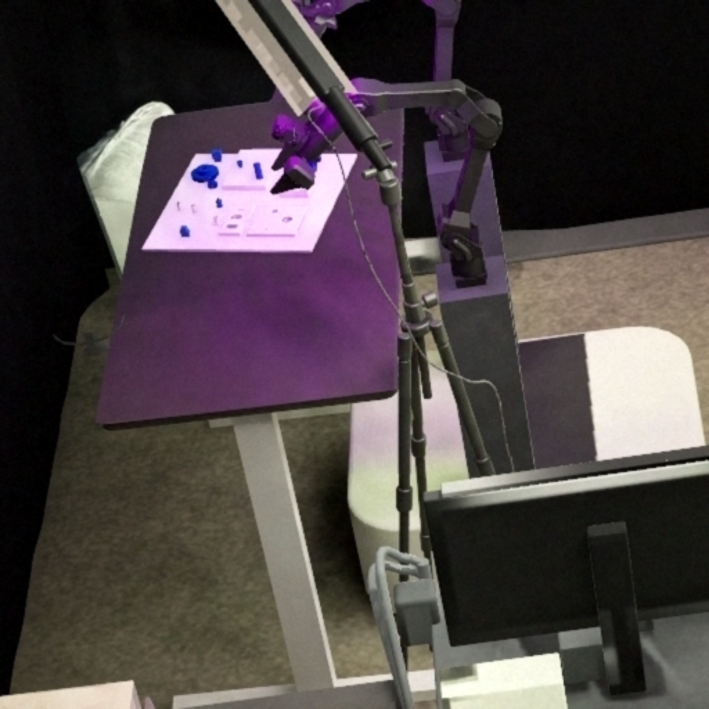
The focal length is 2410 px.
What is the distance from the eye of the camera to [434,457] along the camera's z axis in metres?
5.36

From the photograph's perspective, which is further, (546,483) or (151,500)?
(151,500)

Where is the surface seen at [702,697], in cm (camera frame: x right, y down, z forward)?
(55.5, 54.6, 384.9)

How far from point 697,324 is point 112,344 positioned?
180.2cm

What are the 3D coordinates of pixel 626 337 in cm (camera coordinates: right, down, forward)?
(63.2, -4.0, 560.8)

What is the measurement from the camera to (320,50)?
4569 mm

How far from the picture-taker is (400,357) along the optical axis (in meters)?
4.56

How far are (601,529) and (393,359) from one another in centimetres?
109.4

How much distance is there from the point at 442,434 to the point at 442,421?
0.05 m

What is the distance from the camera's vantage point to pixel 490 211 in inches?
209.32

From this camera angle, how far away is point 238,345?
4.84 metres

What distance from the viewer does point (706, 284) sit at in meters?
6.24

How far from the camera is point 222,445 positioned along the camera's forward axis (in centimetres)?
601.3

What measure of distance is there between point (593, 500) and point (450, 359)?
95.8cm

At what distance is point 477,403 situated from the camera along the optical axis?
499.8cm

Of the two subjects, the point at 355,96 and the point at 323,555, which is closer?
the point at 355,96

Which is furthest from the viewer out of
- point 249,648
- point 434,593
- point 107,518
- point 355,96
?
point 107,518

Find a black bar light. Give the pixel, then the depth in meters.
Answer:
(308, 60), 4.489 meters
